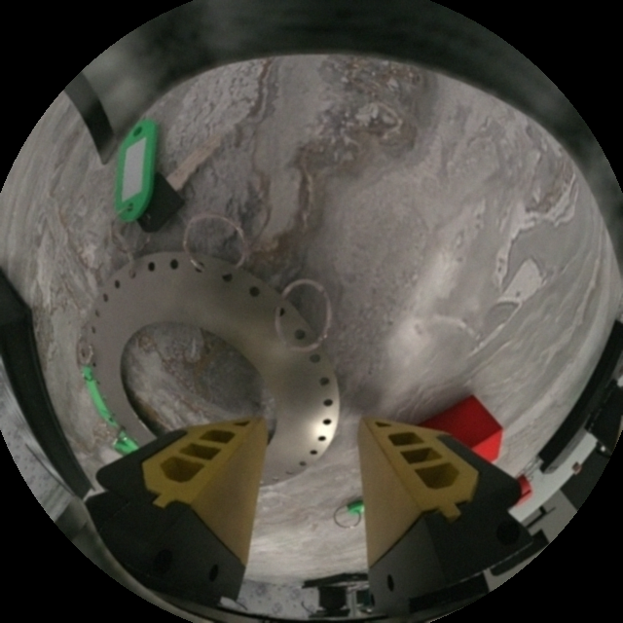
| more remote of the point at (273, 526) and the point at (539, 385) | The point at (273, 526). |
| lens-to-point at (498, 373) distance | 9.2 centimetres. |
| lens-to-point at (547, 269) distance | 7.6 centimetres. |
| point-to-point distance the point at (547, 269)–the point at (273, 526) | 27.8 centimetres. |
| the point at (298, 169) depth from viewpoint | 7.0 centimetres. |
| camera-to-point at (402, 443) distance | 6.7 centimetres. |
| camera-to-point at (463, 145) distance | 6.3 centimetres. |
